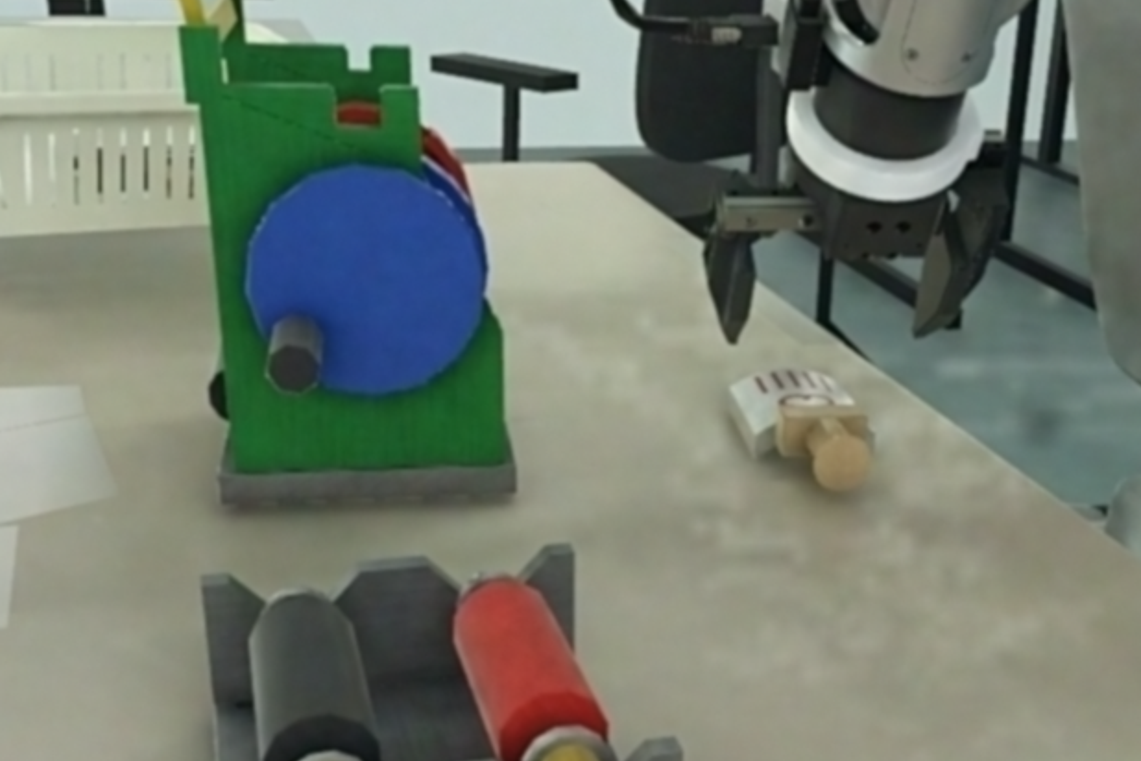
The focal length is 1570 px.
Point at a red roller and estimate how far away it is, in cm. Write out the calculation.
Location: (536, 680)
Endpoints: (487, 728), (585, 677)
Size in pixels = √((585 − 487)² + (728 − 677)²) = 110 px
Actual size ≈ 2.6 cm
Depth = focal length × actual size / size in pixels = 1570 × 2.6 / 110 = 37.1 cm
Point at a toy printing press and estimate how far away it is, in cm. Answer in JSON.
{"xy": [294, 148], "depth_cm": 51.6}
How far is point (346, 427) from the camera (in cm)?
56.0
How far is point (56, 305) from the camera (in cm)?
78.5
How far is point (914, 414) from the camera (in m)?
0.693
